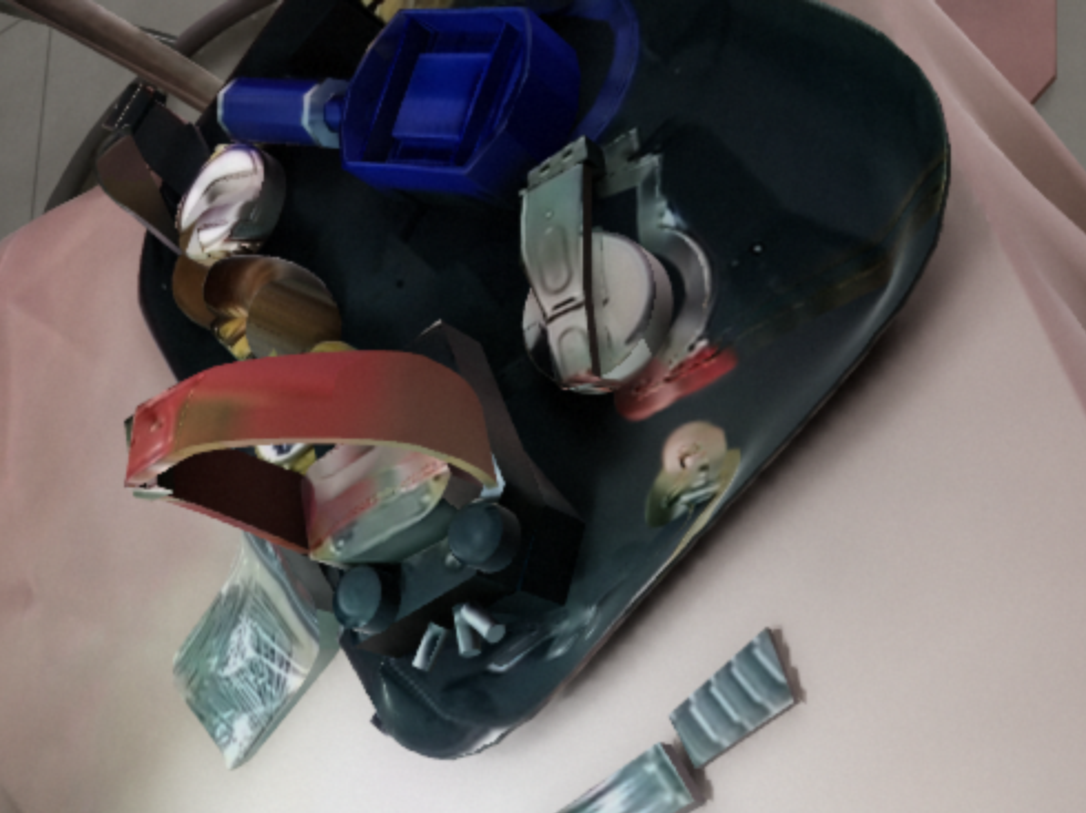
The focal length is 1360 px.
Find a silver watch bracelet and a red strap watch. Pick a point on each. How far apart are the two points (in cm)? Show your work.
Silver watch bracelet: pixel (641, 791), depth ≈ 27.8 cm
Red strap watch: pixel (362, 488), depth ≈ 29.1 cm
Offset in the image plane ≈ 8.5 cm
Depth offset = 29.1 − 27.8 = 1.3 cm
Distance = √(offset in the image plane² + depth offset²) = √(8.5² + 1.3²) = 8.6 cm
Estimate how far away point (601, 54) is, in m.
0.35
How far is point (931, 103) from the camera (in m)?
0.26
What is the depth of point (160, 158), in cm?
43.6
